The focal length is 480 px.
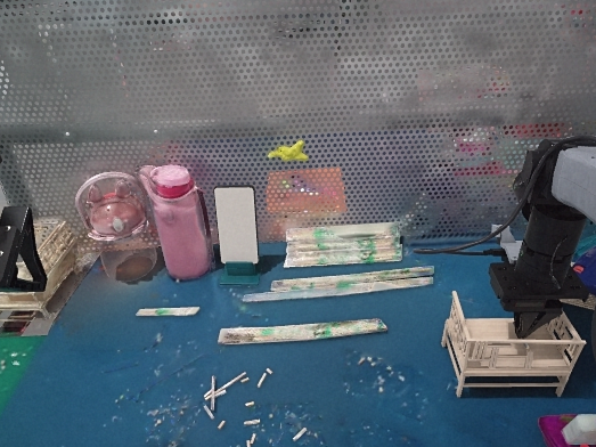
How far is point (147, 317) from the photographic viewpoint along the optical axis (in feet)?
2.64

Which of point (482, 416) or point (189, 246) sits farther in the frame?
point (189, 246)

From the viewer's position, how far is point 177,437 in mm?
612

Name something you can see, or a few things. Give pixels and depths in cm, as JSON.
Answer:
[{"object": "phone", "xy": [241, 234], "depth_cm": 85.6}, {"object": "pink bunny cup", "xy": [124, 242], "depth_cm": 83.8}, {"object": "pink water bottle", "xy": [180, 245], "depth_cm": 84.8}]

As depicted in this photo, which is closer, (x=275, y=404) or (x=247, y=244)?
(x=275, y=404)

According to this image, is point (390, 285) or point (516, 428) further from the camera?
point (390, 285)

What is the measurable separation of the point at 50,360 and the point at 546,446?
0.71 metres

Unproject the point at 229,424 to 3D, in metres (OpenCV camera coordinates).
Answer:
(-0.091, 0.267, 0.625)

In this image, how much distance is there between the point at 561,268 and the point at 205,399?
0.48 meters

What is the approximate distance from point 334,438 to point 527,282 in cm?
30.9

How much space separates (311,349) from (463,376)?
22.3 centimetres

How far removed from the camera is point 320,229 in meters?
0.94

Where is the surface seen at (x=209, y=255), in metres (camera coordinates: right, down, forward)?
(-0.168, 0.063, 0.903)

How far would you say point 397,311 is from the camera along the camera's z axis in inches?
31.26

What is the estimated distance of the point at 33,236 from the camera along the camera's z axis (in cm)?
38.4

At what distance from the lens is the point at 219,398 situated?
0.66 metres

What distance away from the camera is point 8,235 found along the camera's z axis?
34.6 centimetres

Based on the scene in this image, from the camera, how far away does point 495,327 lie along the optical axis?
686 mm
